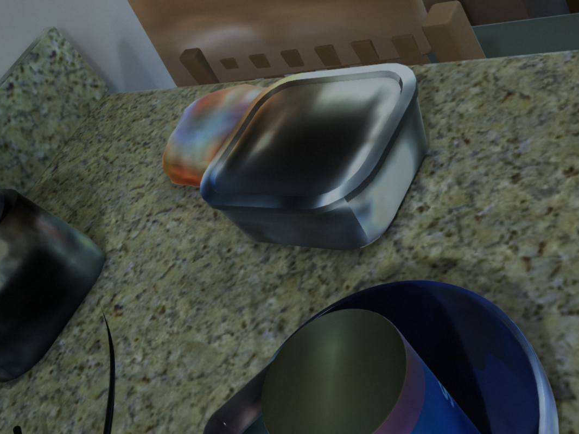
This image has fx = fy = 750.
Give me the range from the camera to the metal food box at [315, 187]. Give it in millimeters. Approx. 521 mm
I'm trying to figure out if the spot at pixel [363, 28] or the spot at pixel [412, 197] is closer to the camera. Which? The spot at pixel [412, 197]
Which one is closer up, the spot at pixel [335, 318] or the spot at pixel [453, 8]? The spot at pixel [335, 318]
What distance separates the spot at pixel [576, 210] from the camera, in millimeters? Approx. 469 mm
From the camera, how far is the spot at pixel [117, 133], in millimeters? Approx. 888 mm
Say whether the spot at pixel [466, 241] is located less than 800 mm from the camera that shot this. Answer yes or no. Yes
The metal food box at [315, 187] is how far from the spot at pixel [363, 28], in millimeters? Approx. 329 mm
